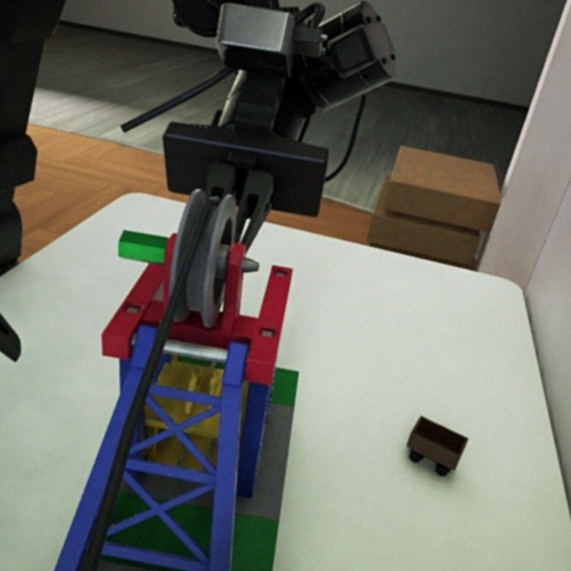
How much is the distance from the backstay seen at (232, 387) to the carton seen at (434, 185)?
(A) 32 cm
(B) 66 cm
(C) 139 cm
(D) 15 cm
(C) 139 cm
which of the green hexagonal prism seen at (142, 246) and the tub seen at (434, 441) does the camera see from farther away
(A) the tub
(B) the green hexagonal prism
(A) the tub
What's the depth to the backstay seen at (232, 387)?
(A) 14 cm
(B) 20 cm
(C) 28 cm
(C) 28 cm
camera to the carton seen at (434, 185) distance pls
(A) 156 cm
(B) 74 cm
(A) 156 cm
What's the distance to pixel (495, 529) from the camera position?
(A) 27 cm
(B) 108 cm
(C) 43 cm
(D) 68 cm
(C) 43 cm
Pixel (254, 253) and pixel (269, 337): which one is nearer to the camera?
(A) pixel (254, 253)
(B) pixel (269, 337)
(B) pixel (269, 337)
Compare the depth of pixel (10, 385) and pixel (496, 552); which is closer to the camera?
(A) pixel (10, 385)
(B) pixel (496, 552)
(B) pixel (496, 552)
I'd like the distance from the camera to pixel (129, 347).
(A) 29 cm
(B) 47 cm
(A) 29 cm
